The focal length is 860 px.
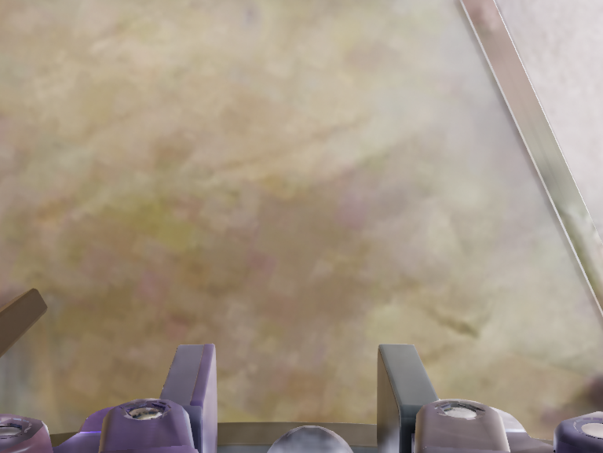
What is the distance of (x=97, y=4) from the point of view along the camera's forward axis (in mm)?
909

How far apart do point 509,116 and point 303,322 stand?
0.317 m

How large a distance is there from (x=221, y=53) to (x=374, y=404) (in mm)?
424

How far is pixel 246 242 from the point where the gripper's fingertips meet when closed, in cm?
78.3

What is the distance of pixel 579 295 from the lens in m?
0.964

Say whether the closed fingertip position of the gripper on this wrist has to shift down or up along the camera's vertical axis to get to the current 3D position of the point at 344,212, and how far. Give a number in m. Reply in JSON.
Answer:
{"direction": "up", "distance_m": 0.047}

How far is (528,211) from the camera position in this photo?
950 mm

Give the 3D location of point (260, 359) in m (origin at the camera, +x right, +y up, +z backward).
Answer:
(-0.046, -0.148, -0.965)

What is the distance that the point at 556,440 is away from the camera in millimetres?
116

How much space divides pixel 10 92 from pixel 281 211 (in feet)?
1.042

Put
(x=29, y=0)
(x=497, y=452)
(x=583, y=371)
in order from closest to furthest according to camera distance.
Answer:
1. (x=497, y=452)
2. (x=29, y=0)
3. (x=583, y=371)

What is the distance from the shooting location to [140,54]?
0.917m

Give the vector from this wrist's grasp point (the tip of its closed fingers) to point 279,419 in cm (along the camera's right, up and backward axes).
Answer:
(-2.4, -18.5, -80.8)

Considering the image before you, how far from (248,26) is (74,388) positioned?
17.45 inches

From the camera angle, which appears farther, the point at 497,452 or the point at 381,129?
the point at 381,129

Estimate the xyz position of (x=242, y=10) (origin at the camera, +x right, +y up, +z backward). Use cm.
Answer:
(-6.3, 22.8, -91.4)

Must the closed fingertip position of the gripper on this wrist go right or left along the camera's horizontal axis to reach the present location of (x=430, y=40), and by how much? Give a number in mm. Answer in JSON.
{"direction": "right", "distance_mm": 138}

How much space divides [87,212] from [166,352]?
0.584 ft

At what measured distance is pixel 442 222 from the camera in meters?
0.949

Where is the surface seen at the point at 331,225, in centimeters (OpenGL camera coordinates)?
(3.3, 0.1, -94.7)

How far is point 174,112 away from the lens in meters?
0.926

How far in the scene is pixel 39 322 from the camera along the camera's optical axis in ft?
3.129

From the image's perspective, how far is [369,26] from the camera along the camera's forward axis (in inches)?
36.19

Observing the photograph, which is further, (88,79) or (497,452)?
(88,79)

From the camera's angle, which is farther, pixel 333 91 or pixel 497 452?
pixel 333 91

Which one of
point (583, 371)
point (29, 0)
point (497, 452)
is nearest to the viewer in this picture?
point (497, 452)

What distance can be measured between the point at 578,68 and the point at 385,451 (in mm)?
846
